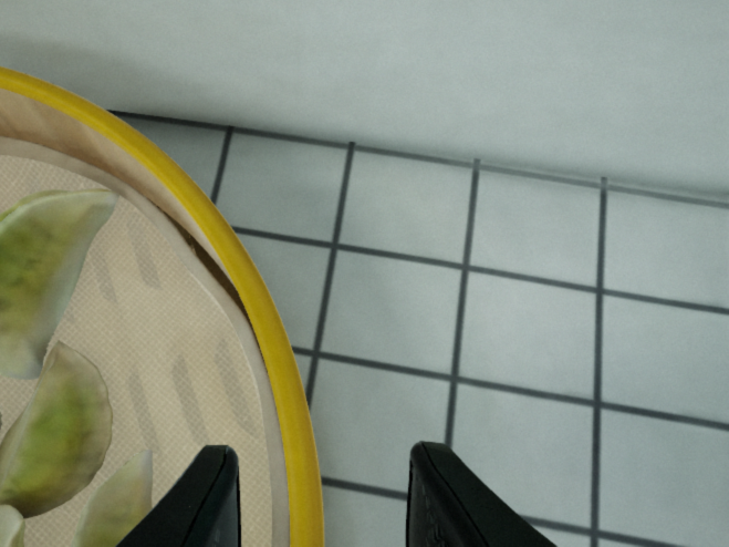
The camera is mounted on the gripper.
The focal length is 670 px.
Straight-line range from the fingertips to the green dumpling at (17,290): 0.12 metres.
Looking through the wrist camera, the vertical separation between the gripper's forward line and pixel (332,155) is 0.04 metres up.
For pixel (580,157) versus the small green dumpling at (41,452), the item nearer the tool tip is the small green dumpling at (41,452).
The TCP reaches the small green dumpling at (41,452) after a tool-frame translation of 0.07 metres left, 0.03 metres down and 0.06 metres forward.
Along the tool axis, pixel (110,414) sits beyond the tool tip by 0.07 metres.
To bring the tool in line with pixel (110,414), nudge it left.
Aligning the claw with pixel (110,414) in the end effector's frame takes 0.06 metres left and 0.03 metres down.
